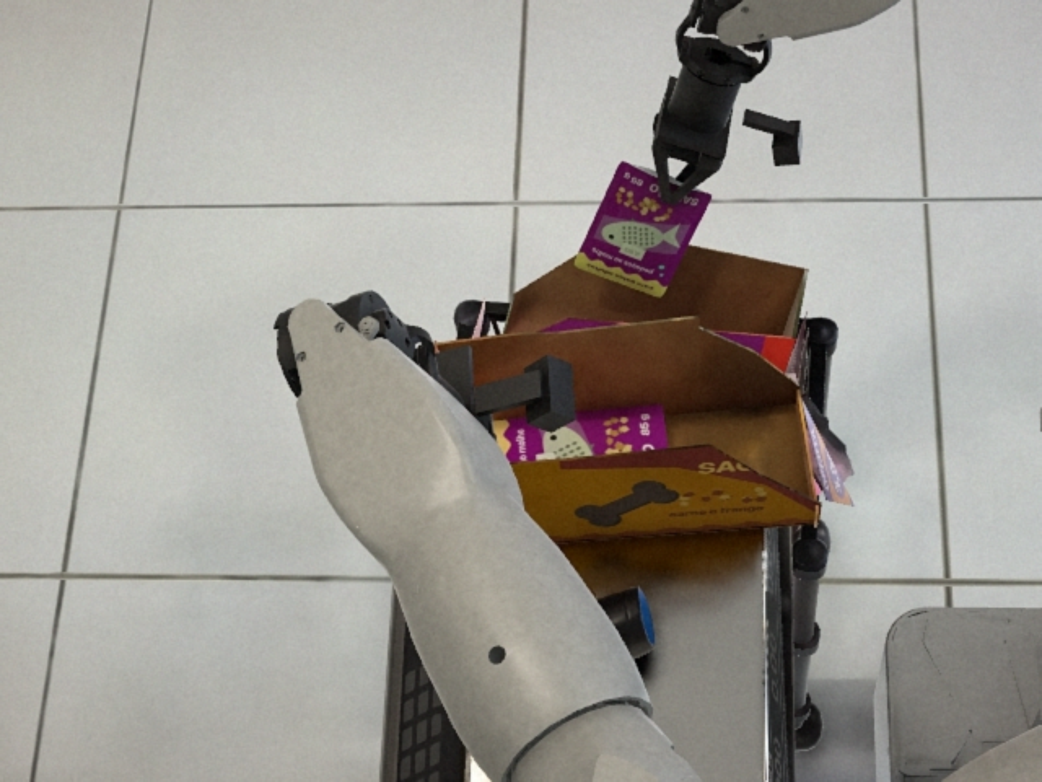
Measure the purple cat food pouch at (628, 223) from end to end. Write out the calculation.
Actual span ≈ 9.5 cm
Edges: (597, 209), (685, 249)
Span in the image = √((685 - 597)² + (249 - 209)²) = 97 px
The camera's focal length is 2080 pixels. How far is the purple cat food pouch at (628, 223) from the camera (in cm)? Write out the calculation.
Distance from the camera = focal length × actual span / span in the image = 2080 × 9.5 / 97 = 203.7 cm
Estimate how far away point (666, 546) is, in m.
1.588
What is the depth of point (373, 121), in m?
3.009
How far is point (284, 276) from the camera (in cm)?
290.0
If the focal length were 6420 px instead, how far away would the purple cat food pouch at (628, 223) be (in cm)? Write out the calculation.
Distance from the camera = focal length × actual span / span in the image = 6420 × 9.5 / 97 = 628.8 cm
